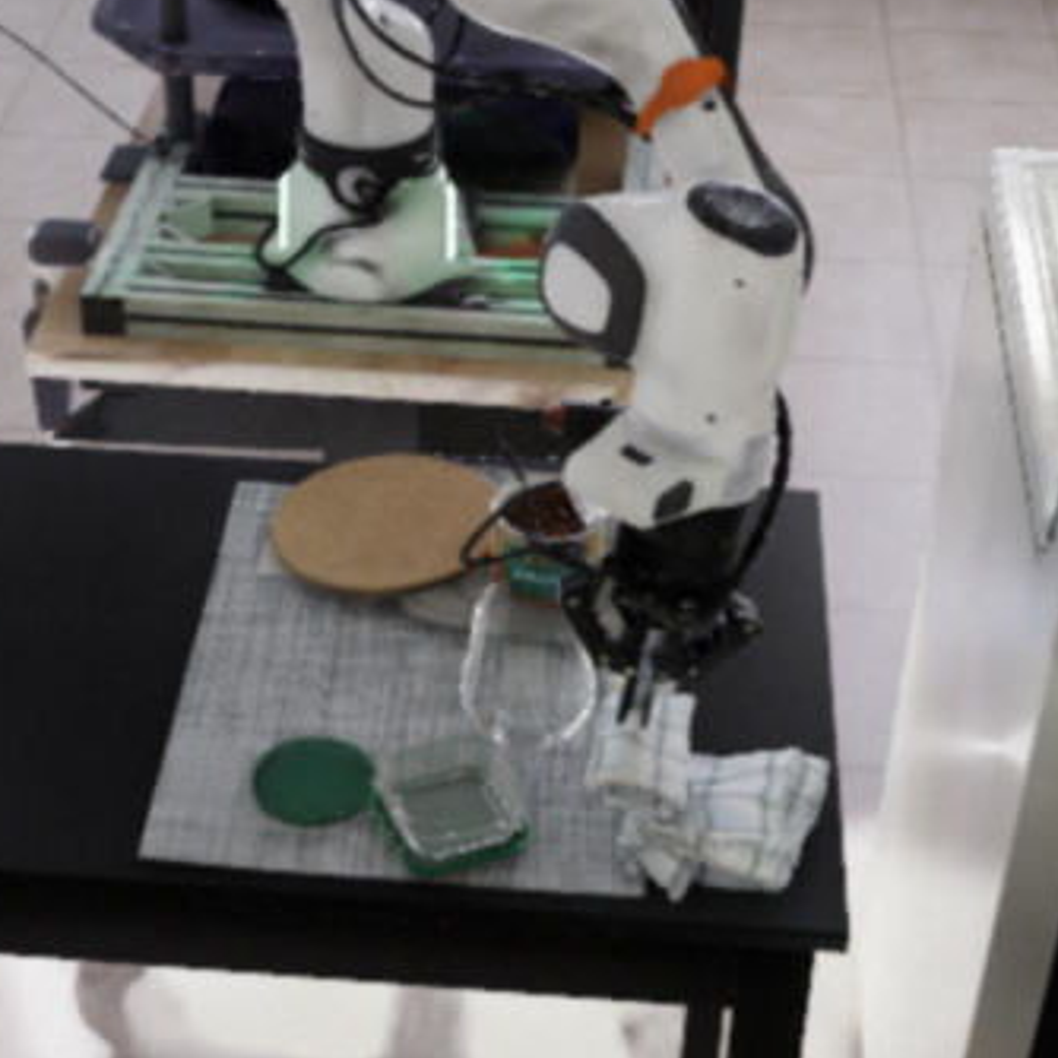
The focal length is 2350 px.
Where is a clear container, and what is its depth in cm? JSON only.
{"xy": [448, 790], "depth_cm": 157.1}
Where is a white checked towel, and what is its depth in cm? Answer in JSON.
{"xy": [669, 841], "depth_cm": 147.6}
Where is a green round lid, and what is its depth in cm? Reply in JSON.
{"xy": [318, 796], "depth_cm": 157.3}
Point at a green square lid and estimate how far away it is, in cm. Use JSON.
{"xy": [429, 866], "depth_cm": 151.5}
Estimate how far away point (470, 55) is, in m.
2.232
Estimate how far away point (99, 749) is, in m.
1.619
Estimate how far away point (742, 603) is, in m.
1.488
